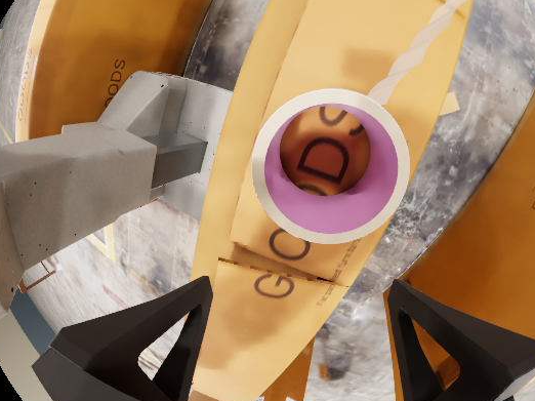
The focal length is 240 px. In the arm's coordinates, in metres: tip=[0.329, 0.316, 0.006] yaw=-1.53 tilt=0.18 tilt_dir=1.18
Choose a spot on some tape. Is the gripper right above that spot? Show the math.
Tape: at (440, 22)
Where the gripper would land: (315, 238)
Gap right in the picture: about 0.086 m
Gap up in the picture: about 0.166 m
Picture right, in the arm's axes = (cos(yaw), sin(yaw)) = (cos(-1.53), sin(-1.53)) = (0.041, -0.999)
Picture up, in the arm's axes = (-sin(yaw), cos(yaw)) = (0.999, 0.041)
Move = gap right * picture right + gap up * picture up = 0.086 * (0.041, -0.999) + 0.166 * (0.999, 0.041) = (0.169, -0.079) m
New position = tip + move = (0.329, 0.316) + (0.169, -0.079) = (0.498, 0.237) m
Distance to move = sqrt(0.169^2 + (-0.079)^2) = 0.187 m
Lined up (within 0.02 m)? 0.187 >= 0.02, so no
